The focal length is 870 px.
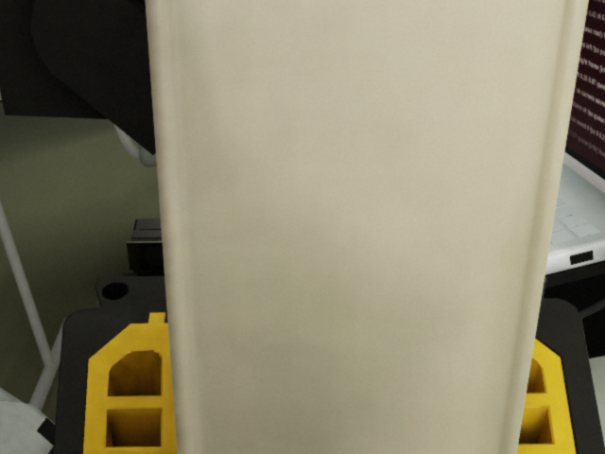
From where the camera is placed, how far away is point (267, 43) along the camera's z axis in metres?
0.11

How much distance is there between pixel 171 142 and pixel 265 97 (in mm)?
13

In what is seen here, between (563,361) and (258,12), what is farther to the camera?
(563,361)

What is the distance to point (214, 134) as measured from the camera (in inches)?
4.42

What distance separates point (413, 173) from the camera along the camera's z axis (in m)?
0.12

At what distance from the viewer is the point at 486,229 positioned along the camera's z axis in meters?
0.12

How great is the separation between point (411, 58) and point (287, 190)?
0.02 metres

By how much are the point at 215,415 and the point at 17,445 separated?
0.962 ft

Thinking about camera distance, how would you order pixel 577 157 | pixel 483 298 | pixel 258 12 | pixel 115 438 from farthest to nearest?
pixel 577 157, pixel 115 438, pixel 483 298, pixel 258 12

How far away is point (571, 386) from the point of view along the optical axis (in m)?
0.18

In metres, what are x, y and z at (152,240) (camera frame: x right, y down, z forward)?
(-0.037, 0.003, 0.215)

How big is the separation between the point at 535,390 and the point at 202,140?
0.358ft

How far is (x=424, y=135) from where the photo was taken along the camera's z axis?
0.373 feet

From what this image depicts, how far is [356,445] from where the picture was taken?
137mm

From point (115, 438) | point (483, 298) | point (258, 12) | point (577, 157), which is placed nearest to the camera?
point (258, 12)

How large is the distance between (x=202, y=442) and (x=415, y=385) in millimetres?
34

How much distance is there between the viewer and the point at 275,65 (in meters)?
0.11

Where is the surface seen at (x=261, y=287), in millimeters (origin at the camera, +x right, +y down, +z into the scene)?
(-6, 8, 123)

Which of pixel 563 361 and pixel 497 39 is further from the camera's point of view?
pixel 563 361

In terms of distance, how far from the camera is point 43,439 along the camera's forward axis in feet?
1.33

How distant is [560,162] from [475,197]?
1.2 cm

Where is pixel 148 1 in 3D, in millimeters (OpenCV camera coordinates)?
(-18, -27, 104)

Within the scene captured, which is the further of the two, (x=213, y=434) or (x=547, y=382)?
(x=547, y=382)
